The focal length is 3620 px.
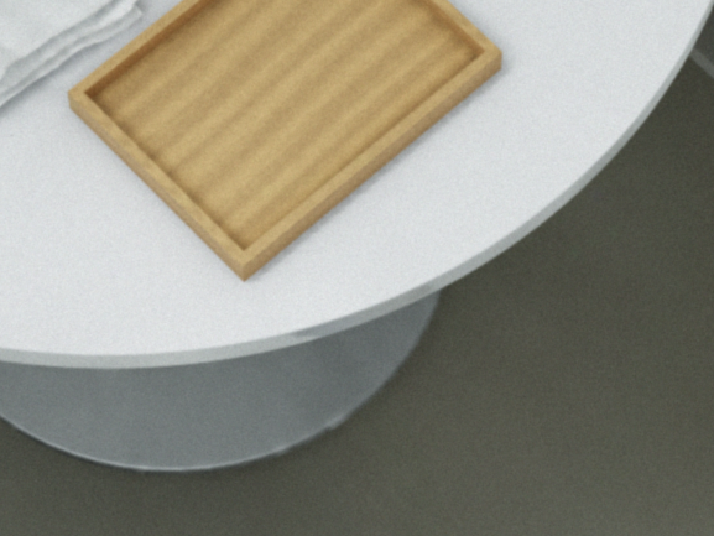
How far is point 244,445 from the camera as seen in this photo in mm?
3185

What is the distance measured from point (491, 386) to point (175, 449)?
0.29 meters

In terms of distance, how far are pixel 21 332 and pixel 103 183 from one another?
0.12 meters

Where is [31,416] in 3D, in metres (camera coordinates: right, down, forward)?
(-0.287, 0.131, 3.198)

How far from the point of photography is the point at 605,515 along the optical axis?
10.390 ft

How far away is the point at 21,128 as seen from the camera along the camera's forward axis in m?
2.50

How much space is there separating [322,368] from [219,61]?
0.74 metres

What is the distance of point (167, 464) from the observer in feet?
10.43

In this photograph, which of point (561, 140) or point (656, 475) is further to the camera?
point (656, 475)

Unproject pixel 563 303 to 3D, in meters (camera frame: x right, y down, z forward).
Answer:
(0.186, 0.032, 3.252)

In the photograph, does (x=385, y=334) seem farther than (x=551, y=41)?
Yes

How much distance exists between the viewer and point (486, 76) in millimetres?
2503

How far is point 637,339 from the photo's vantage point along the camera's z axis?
3237 mm

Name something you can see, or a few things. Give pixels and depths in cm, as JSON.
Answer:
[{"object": "wooden tray wall", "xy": [334, 191], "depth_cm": 244.8}]

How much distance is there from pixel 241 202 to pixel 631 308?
0.85 m

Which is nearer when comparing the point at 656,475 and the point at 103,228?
the point at 103,228

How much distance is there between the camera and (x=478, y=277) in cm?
326.3

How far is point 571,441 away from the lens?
3.20 metres
